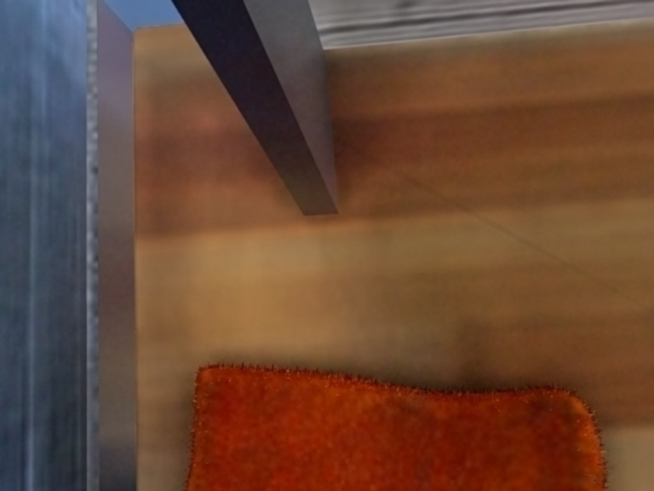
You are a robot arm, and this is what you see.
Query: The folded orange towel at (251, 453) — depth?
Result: Roughly 0.186 m from the viewpoint.
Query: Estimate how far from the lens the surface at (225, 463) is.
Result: The surface at (225, 463) sits about 0.186 m away.
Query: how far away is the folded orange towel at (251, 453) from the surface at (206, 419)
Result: Around 0.014 m, point to point.
